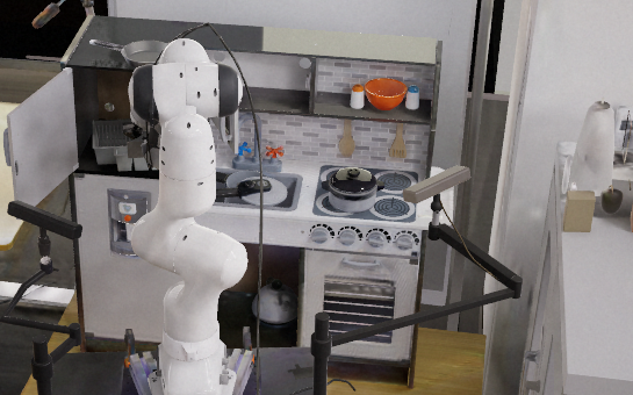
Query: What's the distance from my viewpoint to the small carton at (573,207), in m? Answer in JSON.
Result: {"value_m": 3.01}
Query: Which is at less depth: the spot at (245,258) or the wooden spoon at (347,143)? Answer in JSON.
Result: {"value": "spot at (245,258)"}
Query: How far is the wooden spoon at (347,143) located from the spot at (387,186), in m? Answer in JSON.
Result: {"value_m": 0.16}
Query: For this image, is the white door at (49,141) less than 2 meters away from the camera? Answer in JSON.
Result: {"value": false}
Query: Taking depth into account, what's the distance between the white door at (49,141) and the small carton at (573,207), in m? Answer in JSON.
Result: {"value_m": 1.23}
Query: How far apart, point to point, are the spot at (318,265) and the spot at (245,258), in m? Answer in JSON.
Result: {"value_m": 0.79}
